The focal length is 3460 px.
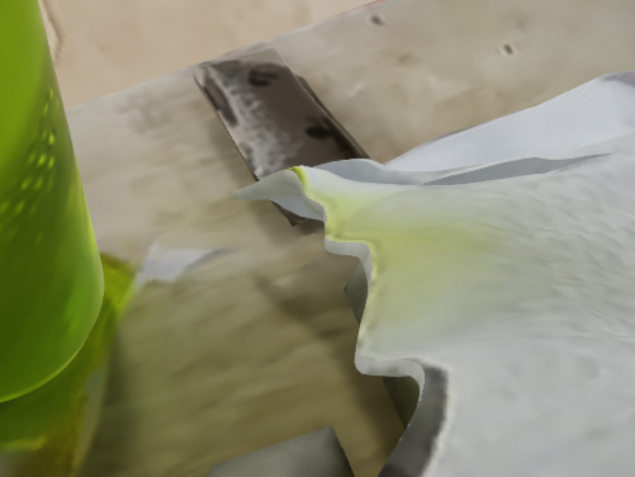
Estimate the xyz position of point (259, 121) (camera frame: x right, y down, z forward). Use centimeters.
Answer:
(-1.9, -3.9, 113.8)

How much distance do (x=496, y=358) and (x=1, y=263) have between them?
0.205 metres

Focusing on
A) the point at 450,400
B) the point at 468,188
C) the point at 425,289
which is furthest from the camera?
the point at 468,188

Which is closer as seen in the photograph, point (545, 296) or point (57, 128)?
point (545, 296)

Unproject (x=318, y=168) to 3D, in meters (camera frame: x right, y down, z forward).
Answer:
(0.000, -0.022, 1.071)

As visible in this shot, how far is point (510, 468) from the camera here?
87.0 cm

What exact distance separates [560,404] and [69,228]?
9.28 inches

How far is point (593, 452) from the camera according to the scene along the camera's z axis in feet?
2.835

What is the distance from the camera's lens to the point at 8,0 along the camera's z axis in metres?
0.986

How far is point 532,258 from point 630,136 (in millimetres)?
105

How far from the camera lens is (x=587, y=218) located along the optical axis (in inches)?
39.33

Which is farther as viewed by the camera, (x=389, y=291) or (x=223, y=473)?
(x=223, y=473)

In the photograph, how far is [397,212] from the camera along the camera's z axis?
3.332 ft

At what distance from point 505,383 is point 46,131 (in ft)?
0.669

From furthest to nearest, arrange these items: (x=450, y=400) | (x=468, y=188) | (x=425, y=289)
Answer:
(x=468, y=188), (x=425, y=289), (x=450, y=400)

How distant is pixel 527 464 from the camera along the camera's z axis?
869 mm

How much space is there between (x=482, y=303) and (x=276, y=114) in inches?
8.41

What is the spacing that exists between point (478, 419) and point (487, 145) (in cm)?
22.3

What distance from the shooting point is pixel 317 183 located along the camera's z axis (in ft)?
3.446

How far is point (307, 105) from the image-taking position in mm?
1147

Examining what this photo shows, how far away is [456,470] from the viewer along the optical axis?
875 millimetres

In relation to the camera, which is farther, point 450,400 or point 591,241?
point 591,241

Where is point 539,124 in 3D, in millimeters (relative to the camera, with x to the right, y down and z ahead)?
(70, -36, 1095)
